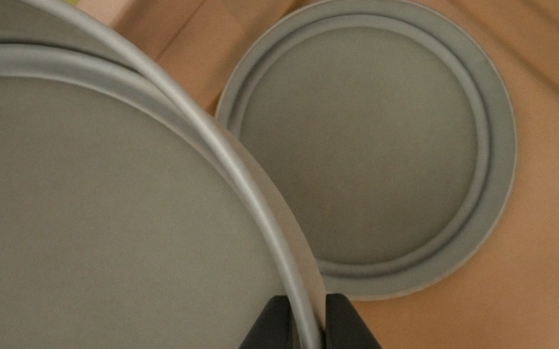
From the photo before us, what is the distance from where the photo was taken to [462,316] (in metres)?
0.379

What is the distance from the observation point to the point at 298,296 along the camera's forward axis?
0.299 ft

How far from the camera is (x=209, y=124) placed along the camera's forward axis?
0.314 ft

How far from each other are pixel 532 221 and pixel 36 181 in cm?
29.9

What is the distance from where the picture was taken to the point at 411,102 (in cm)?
36.9

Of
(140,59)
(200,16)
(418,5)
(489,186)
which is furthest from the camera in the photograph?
(489,186)

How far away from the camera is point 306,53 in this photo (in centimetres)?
36.8

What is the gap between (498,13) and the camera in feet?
1.121

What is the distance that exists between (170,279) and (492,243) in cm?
27.7

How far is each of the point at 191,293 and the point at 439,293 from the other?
26.9cm

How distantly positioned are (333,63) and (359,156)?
0.052 metres

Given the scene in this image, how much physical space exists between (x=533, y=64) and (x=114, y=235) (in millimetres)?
289

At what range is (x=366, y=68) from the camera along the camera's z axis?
368mm

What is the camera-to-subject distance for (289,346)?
0.094 metres

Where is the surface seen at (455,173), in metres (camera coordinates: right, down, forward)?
(0.095, 0.000, 0.370)

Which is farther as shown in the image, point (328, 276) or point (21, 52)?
point (328, 276)

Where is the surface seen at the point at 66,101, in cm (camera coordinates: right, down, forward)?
(-4.3, -1.5, 14.3)

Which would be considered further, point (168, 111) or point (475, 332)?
point (475, 332)

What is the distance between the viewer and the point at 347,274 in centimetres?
37.2

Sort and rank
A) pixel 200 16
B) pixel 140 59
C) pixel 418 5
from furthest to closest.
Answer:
pixel 418 5
pixel 200 16
pixel 140 59

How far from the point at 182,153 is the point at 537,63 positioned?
27.5 cm

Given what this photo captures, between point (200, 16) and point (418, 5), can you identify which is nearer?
point (200, 16)

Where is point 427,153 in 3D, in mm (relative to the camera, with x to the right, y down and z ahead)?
(80, -11, 370)
